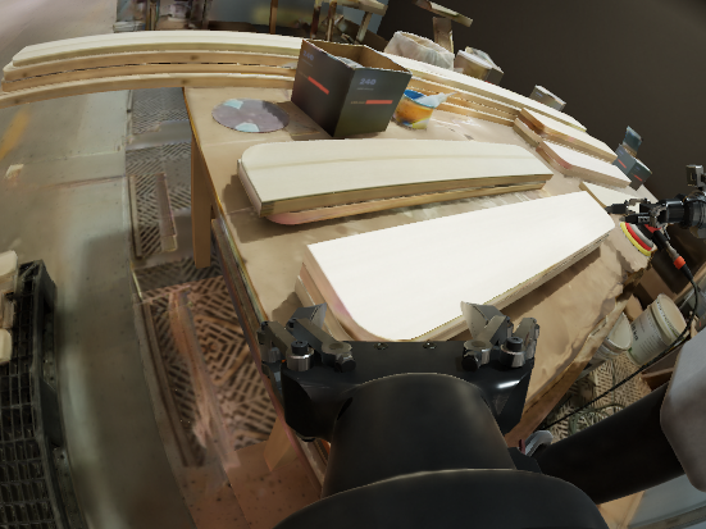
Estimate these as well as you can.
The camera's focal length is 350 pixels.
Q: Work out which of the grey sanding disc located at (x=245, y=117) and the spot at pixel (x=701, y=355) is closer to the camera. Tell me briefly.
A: the spot at pixel (x=701, y=355)
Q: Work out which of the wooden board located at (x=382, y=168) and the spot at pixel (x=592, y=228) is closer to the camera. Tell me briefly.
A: the wooden board located at (x=382, y=168)
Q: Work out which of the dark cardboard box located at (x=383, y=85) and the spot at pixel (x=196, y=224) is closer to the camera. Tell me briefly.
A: the dark cardboard box located at (x=383, y=85)
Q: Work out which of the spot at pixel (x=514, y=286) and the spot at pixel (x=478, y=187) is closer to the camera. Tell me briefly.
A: the spot at pixel (x=514, y=286)
